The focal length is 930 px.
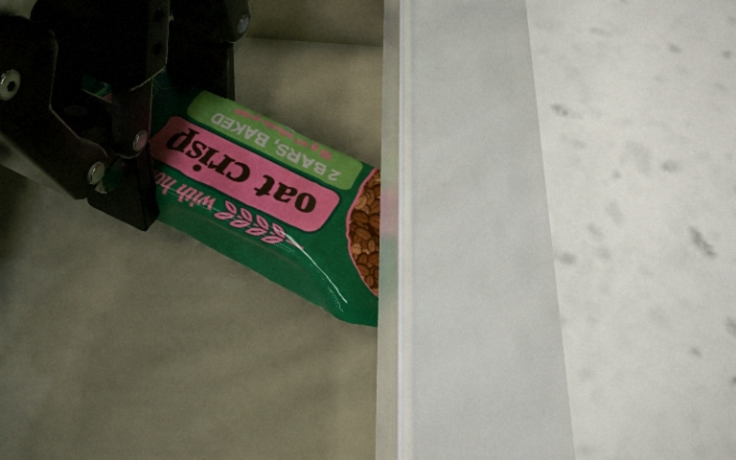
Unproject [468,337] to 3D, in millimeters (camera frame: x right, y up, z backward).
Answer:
(12, -13, -113)

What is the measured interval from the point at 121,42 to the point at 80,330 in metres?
0.106

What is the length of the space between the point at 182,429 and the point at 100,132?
0.309 ft

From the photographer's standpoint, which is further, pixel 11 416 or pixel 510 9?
pixel 11 416

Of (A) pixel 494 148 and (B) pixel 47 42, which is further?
(B) pixel 47 42

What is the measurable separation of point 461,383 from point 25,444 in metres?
0.199

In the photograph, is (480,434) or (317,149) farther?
(317,149)

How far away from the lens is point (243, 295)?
0.303 m

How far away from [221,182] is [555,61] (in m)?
0.147

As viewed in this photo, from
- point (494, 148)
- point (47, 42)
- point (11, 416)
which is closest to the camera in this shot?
point (494, 148)

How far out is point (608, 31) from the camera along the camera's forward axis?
0.480ft

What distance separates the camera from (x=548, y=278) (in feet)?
0.391

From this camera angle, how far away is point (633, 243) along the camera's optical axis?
0.404ft

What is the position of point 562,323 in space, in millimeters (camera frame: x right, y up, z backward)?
(24, -12, -115)

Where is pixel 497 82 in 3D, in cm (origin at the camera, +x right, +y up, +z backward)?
(1.9, 2.2, -13.8)

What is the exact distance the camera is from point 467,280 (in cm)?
11.8

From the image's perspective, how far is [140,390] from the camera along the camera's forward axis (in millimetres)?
282

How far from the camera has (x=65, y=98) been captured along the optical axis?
23.8cm

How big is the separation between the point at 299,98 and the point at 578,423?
0.262m

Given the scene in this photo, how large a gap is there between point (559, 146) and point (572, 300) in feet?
0.083

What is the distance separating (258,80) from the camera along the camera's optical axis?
358 millimetres

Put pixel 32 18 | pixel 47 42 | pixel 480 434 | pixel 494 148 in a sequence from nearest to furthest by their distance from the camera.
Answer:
pixel 480 434, pixel 494 148, pixel 47 42, pixel 32 18

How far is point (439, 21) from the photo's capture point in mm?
145
